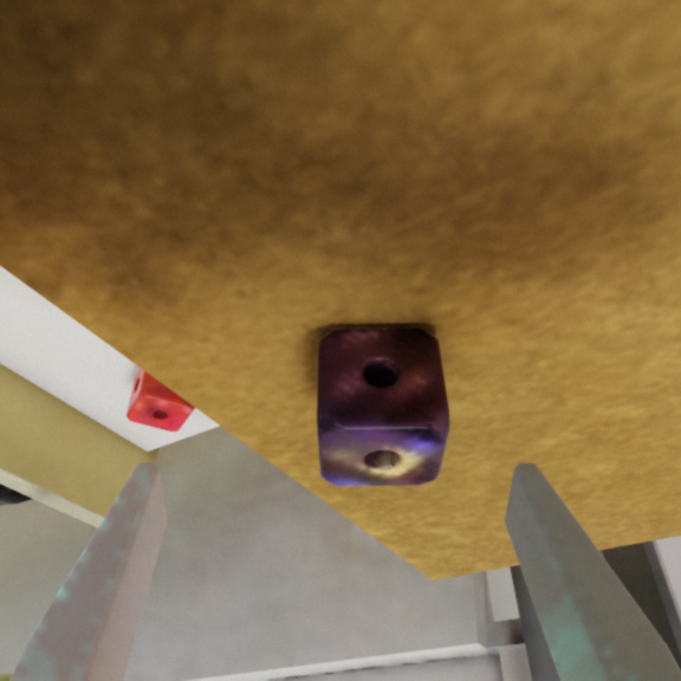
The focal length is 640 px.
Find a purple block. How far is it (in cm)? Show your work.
Pixel: (369, 374)
Edges: (383, 327), (383, 485)
Size in the image = 485 - 327 = 158 px
Physical size ≈ 4.7 cm
Distance from the camera = focal length × physical size / size in the image = 640 × 4.7 / 158 = 19.0 cm
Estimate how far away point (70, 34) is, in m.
0.126
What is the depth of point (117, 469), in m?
0.451
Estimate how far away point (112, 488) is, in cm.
44.2
